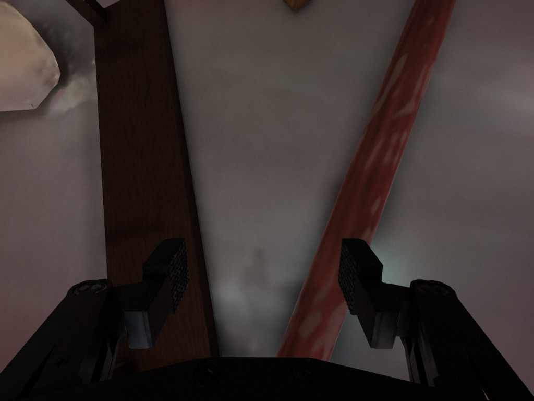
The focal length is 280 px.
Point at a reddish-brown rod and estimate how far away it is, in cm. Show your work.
Pixel: (416, 54)
Edge pixels: (347, 171), (391, 187)
Size in the image = sqrt((391 - 347)^2 + (187 - 171)^2) = 47 px
True size: about 3.2 cm
Depth = focal length * true size / size in the image = 280 * 3.2 / 47 = 19.1 cm
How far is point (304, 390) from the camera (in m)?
0.04
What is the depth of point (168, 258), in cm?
8.6
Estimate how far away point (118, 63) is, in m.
0.30
